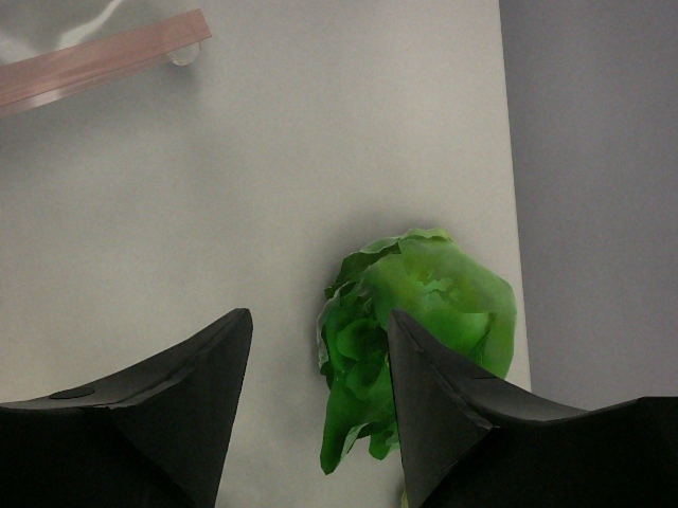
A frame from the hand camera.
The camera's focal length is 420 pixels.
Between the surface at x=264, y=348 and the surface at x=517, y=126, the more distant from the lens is the surface at x=517, y=126.
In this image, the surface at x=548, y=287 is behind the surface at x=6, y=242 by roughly 187 mm.
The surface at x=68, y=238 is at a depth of 214 mm.
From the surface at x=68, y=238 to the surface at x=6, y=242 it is 25 mm.
